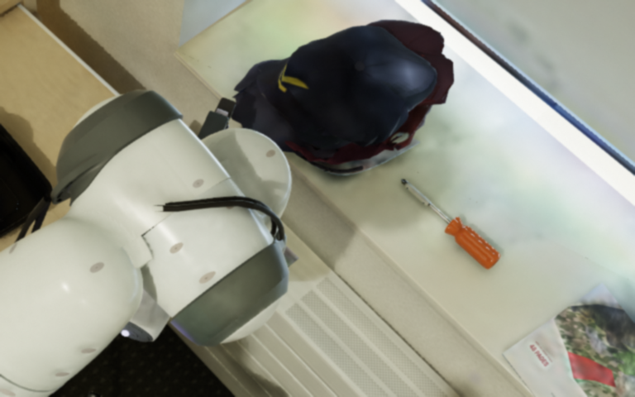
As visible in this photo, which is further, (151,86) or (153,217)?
(151,86)

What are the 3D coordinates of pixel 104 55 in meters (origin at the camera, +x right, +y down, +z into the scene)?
(-0.370, -0.248, 1.804)

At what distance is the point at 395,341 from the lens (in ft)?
5.231

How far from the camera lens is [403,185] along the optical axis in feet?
5.059

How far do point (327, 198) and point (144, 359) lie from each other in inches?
31.96

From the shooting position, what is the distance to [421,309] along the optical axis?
1.517m

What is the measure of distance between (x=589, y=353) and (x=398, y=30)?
540mm

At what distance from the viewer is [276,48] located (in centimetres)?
162.4

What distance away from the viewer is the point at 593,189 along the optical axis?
160.3cm

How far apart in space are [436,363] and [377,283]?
6.04 inches

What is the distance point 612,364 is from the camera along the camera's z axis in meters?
1.455

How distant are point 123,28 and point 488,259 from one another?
2.295 ft

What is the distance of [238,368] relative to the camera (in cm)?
186.1

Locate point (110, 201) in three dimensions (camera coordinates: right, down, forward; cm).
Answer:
(-15.7, 0.2, 78.6)

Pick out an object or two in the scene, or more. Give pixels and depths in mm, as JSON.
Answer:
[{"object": "orange screwdriver", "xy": [477, 252], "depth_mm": 1481}, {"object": "dark blue cap", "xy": [374, 89], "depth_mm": 1420}]

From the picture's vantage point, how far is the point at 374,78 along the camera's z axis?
1423mm

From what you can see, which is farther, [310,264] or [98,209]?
[310,264]

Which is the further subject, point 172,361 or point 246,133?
point 172,361
